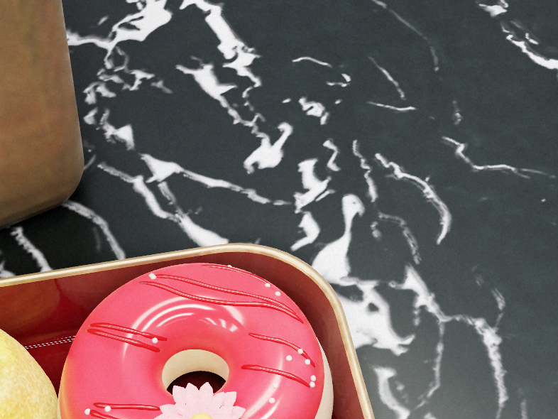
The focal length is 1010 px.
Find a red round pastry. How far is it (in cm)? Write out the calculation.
Location: (116, 365)
Edge pixels: (66, 358), (326, 358)
Span in pixels = 326 - 66 = 260 px
Physical span: about 6.3 cm
Depth = focal length * physical span / span in pixels = 1010 * 6.3 / 260 = 24.5 cm
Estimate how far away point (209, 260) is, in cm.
27.8
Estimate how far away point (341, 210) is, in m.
0.317
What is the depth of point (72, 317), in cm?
27.6
